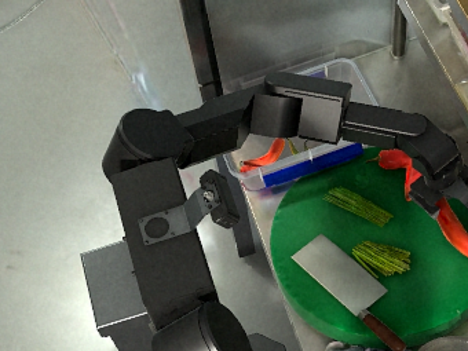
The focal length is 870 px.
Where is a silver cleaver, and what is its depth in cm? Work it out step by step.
Location: (357, 291)
Edges: (345, 306), (372, 276)
Span in the image = √((372 - 345)² + (306 - 276)²) = 40 px
Real span ≈ 8.7 cm
Depth = focal length × real span / span in the image = 870 × 8.7 / 40 = 189.2 cm
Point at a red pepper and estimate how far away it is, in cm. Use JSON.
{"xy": [454, 231], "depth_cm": 176.4}
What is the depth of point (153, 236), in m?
1.38
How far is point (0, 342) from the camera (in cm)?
296.4
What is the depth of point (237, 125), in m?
1.60
